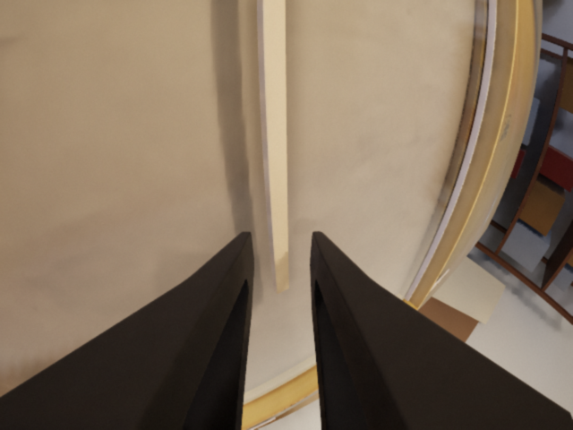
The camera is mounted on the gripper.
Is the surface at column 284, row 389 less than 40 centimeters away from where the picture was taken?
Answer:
Yes
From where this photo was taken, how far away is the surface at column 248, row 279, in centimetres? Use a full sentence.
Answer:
The range from the camera to the surface at column 248, row 279 is 7.0 centimeters.
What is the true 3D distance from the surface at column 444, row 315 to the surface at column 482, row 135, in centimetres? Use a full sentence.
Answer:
The real-world distance between the surface at column 444, row 315 and the surface at column 482, row 135 is approximately 131.5 centimeters.
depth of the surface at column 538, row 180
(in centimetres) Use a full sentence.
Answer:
The camera is separated from the surface at column 538, row 180 by 87.1 centimeters.
